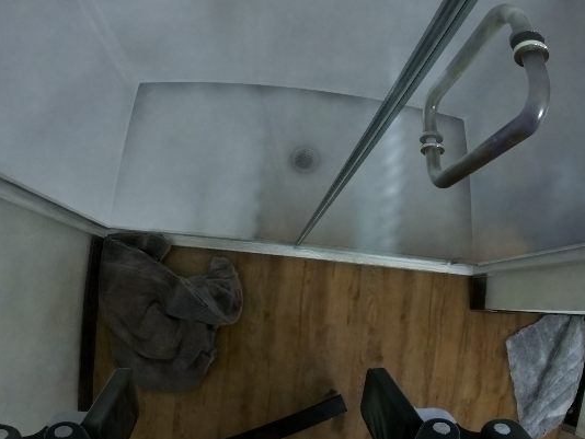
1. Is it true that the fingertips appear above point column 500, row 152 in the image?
No.
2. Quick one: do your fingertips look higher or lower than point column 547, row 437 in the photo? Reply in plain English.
The fingertips are higher in the photo.
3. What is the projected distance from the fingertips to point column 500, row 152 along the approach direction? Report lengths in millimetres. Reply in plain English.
Around 123 millimetres to go.
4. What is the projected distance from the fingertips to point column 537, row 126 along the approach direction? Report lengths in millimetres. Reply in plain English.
Around 75 millimetres to go.
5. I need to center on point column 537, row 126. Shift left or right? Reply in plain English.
My answer: right.
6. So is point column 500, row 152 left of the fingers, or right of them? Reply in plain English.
My answer: right.
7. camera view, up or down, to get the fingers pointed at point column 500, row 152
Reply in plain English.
I'd say up.
